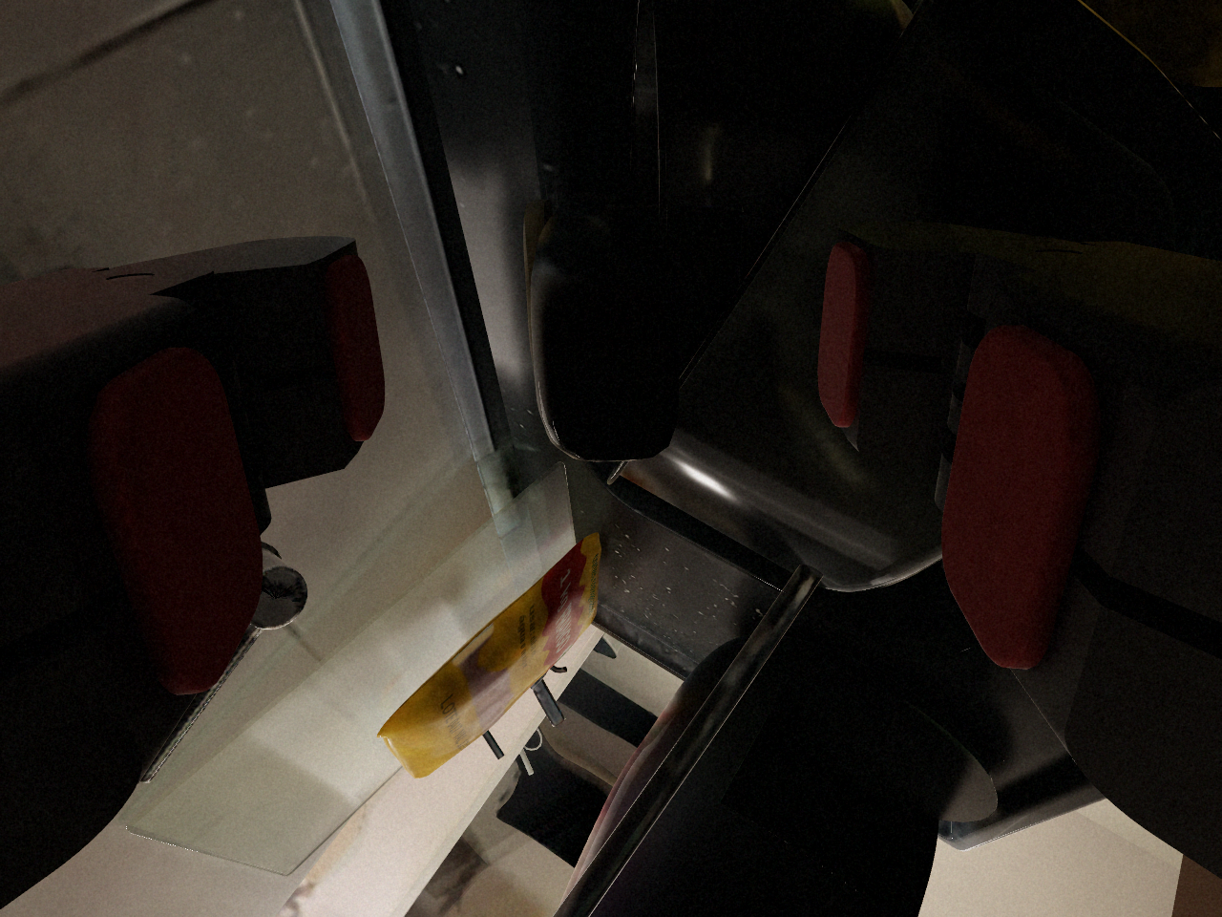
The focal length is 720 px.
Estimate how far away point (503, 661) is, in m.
0.59
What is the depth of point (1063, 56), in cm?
22.7
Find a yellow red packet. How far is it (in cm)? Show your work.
Location: (553, 611)
Edge pixels: (399, 760), (599, 568)
Size in pixels = √((599 − 399)² + (760 − 568)²) = 277 px
Real size ≈ 23.6 cm
Distance from the camera = focal length × real size / size in pixels = 720 × 23.6 / 277 = 61.3 cm
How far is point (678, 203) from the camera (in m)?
0.21
